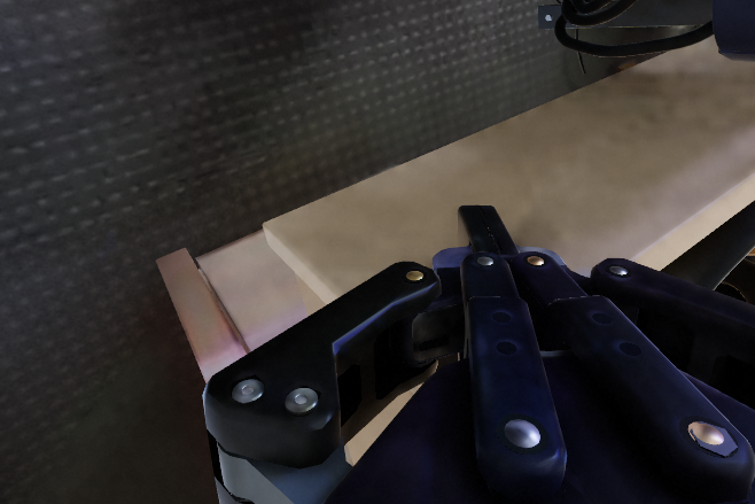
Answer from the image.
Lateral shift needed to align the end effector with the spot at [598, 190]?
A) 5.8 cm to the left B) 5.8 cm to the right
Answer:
B
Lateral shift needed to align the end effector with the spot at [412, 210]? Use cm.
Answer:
1.8 cm to the left
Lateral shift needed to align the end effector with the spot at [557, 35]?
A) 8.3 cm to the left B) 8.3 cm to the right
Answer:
B
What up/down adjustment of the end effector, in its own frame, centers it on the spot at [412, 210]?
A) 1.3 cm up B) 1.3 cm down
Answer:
B
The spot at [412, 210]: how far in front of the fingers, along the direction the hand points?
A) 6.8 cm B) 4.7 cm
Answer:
B
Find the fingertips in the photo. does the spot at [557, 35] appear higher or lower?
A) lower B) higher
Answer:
B
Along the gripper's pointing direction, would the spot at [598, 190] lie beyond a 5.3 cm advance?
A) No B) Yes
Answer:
A
